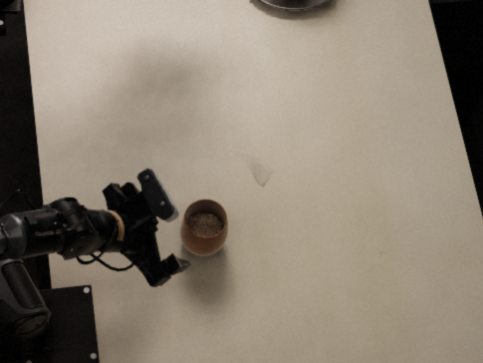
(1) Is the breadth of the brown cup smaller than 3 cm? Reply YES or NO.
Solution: NO
